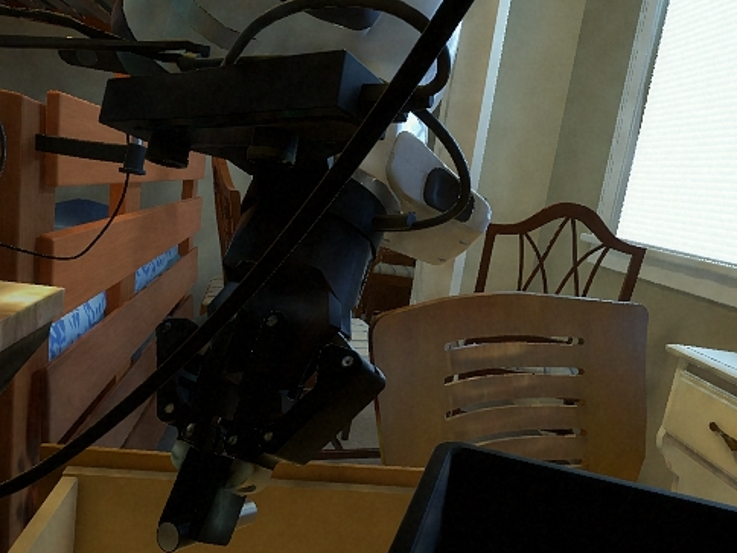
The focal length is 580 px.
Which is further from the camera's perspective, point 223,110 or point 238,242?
point 238,242

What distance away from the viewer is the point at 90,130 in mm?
980

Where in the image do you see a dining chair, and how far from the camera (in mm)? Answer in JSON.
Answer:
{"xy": [638, 255], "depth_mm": 1548}

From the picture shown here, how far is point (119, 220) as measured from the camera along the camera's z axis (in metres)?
1.213

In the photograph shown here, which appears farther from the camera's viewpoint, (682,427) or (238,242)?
(682,427)

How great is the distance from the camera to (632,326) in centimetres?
74.3

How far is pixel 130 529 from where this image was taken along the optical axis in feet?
1.199

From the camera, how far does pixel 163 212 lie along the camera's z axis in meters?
1.630

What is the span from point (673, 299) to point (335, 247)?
1.722 m

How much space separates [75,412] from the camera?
1029mm

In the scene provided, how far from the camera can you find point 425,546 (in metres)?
0.193

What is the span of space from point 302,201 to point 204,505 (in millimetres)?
144

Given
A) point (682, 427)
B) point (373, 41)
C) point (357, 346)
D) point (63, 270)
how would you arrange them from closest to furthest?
point (373, 41) < point (63, 270) < point (682, 427) < point (357, 346)

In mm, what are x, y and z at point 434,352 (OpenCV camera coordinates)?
(71, 81, 606)

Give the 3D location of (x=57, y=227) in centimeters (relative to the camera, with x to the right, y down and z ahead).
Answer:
(-74.7, -11.5, 145.9)

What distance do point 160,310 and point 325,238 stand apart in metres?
1.540

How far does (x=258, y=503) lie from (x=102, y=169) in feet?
2.816

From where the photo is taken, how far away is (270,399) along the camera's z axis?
272 mm
